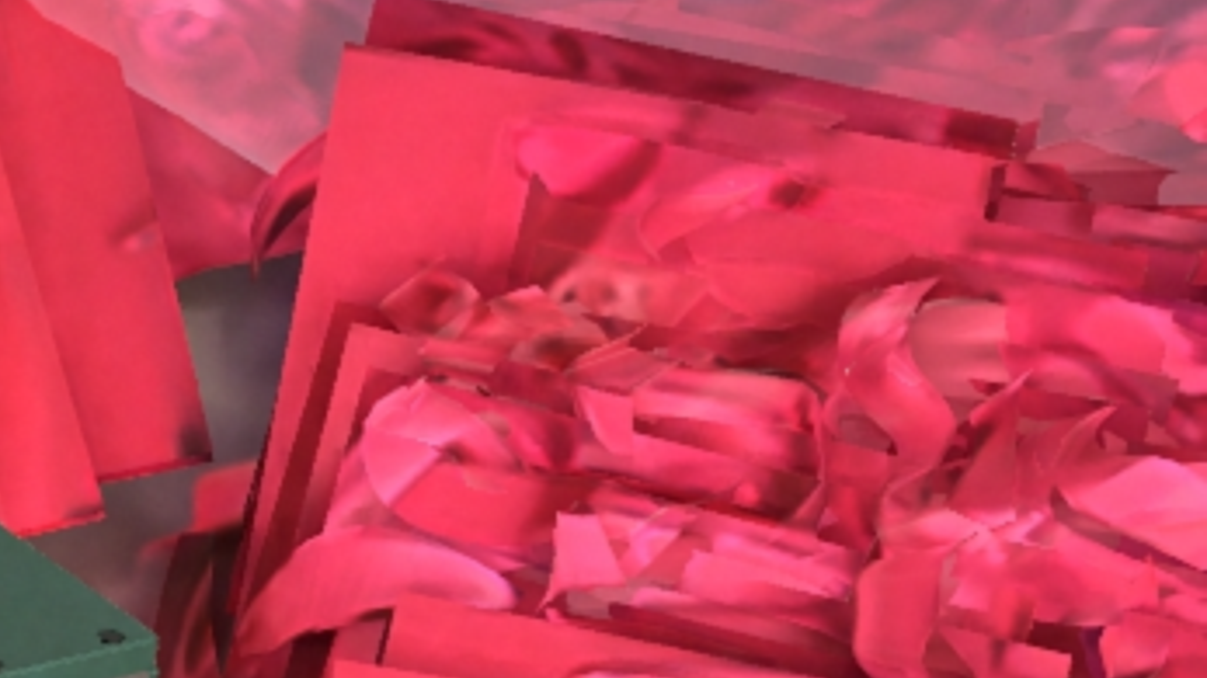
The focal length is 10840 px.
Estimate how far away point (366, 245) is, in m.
2.29
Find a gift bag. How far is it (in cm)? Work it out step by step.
Location: (43, 133)
Endpoints: (21, 229), (149, 184)
Size in pixels = √((149 − 21)² + (229 − 184)²) = 136 px
Physical size ≈ 3.0 cm
Distance = focal length × physical size ÷ size in pixels = 10840 × 3.0 ÷ 136 = 239.1 cm
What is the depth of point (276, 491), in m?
2.29
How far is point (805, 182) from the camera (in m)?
2.28
